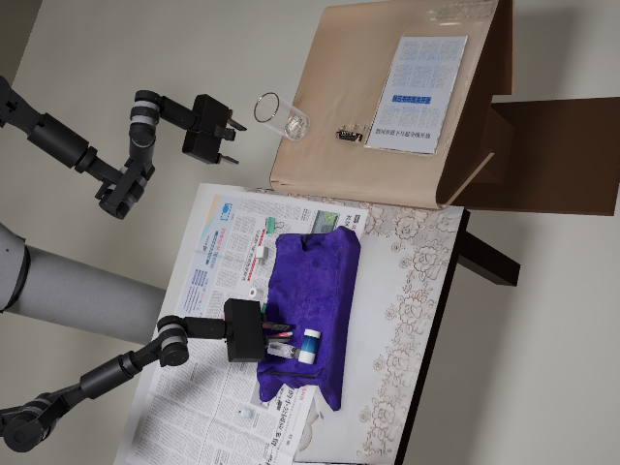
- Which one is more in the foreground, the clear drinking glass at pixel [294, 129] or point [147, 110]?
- I'd say point [147, 110].
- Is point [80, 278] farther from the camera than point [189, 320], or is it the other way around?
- Probably point [80, 278].
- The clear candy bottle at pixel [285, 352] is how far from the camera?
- 1.93 m from the camera.
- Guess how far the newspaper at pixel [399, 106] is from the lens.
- The camera is 1.91 m from the newspaper at pixel [399, 106].
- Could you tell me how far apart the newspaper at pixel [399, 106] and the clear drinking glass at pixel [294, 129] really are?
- Approximately 0.29 m.
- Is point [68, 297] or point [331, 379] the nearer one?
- I'd say point [331, 379].
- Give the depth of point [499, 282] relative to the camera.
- Point [499, 282] sits about 2.13 m away.
